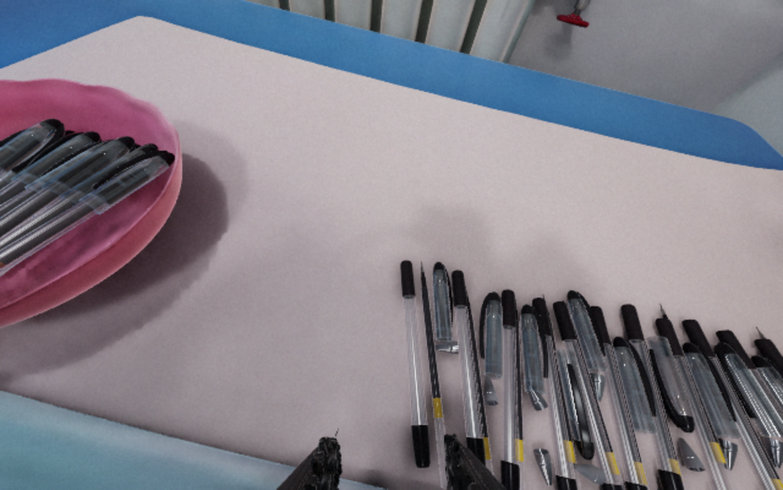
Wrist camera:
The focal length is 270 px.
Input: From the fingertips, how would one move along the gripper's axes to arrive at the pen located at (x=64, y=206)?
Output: Left by 19.4 cm, up by 7.9 cm, forward by 8.6 cm.
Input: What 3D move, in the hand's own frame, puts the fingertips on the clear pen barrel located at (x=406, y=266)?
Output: Right by 1.2 cm, up by 3.5 cm, forward by 12.6 cm.
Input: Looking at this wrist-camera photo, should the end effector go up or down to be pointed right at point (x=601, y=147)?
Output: Up.
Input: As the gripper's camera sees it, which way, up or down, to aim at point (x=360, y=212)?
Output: Up.
